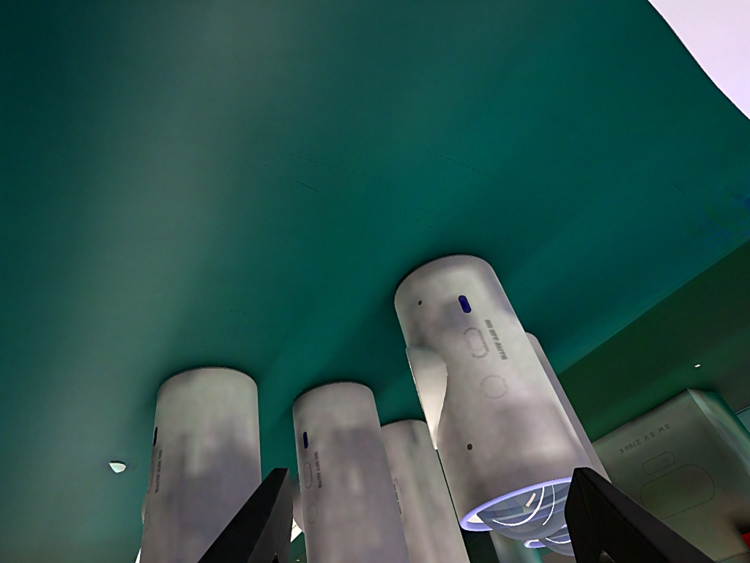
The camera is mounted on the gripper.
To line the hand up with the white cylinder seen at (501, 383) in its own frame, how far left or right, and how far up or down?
Right by 3.1 centimeters, then down by 1.8 centimeters
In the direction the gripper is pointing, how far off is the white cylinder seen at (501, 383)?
5.8 centimeters
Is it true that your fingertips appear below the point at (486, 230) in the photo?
Yes
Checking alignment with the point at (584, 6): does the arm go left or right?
Right
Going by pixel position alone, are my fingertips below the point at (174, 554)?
No
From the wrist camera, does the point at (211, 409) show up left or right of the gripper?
Left
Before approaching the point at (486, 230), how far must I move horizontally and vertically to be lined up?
Right by 3.5 centimeters, then up by 1.7 centimeters
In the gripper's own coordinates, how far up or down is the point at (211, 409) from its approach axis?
Down by 6.0 centimeters
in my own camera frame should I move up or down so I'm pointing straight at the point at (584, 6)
Up
